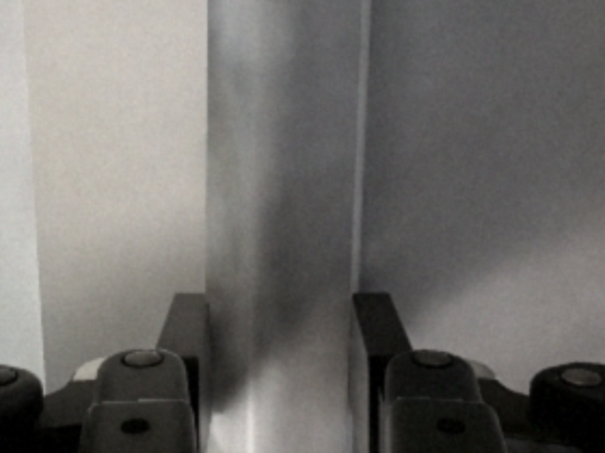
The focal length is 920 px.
closer one (point (288, 300), point (558, 199))	point (288, 300)
front-most of point (575, 206), point (197, 238)	point (575, 206)
point (355, 106) distance from viewpoint (centimetres)	15.7
camera depth of point (279, 70) (centimetres)	14.6
estimated 3D distance, point (197, 238) to point (355, 106) (centimetres)	17.2
spatial distance point (288, 300) to point (279, 70) (centimetres)	3.9
measured depth of point (437, 451) (centimetres)	9.2
